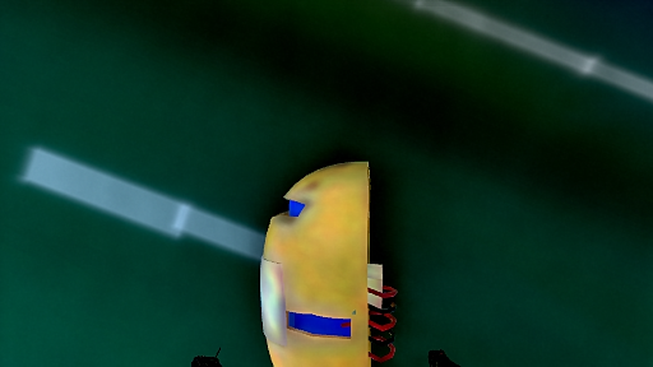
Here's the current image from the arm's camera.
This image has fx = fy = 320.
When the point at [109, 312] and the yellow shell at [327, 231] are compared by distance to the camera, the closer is the yellow shell at [327, 231].
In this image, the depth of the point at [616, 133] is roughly 12.1 cm.
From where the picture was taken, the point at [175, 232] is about 12.3 cm away.
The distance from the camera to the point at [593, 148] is 12.1 cm.
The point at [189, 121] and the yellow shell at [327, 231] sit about 6.9 cm from each other.
